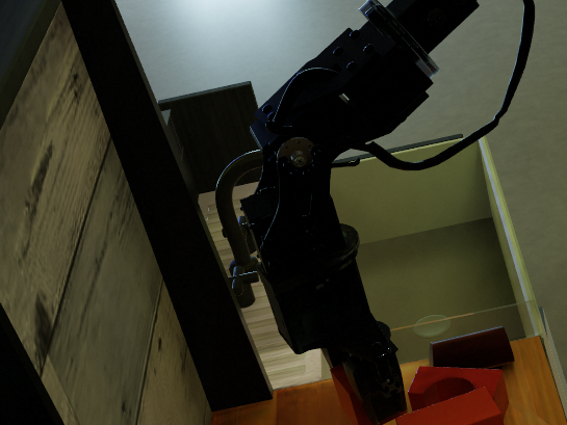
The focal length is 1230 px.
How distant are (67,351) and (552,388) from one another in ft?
1.186

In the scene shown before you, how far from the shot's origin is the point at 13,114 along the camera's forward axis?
0.621 m

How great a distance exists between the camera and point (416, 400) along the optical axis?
817 millimetres

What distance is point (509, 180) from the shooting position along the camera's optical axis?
2176 mm

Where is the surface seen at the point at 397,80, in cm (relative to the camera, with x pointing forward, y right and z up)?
(57.6, 5.4, 6.2)

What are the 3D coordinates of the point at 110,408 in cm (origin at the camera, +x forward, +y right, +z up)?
(67.0, -9.2, -10.6)

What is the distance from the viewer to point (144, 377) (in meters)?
0.749

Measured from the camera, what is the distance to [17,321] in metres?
0.562

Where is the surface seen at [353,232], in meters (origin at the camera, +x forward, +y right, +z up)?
(0.648, 0.037, -0.010)

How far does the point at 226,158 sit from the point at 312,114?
60.5 centimetres

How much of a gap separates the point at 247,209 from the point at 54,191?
4.17 inches

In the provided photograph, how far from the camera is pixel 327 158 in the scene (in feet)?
1.974

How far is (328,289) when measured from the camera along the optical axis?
642mm

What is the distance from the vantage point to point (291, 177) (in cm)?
60.2

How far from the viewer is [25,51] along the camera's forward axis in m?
0.562
